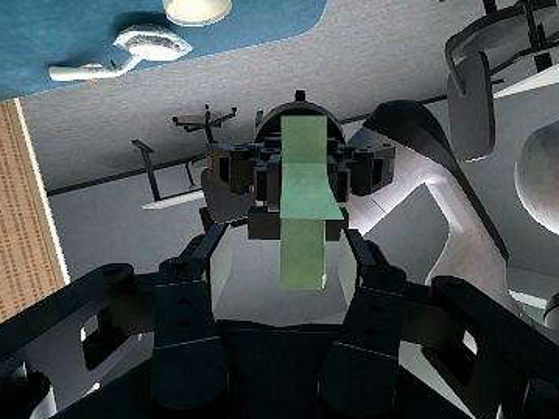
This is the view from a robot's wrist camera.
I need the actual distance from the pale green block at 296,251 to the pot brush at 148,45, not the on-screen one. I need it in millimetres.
About 452 millimetres.
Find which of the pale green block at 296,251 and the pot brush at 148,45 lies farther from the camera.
The pot brush.
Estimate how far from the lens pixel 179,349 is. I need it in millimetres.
About 63 millimetres.
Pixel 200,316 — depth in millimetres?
About 77 millimetres.
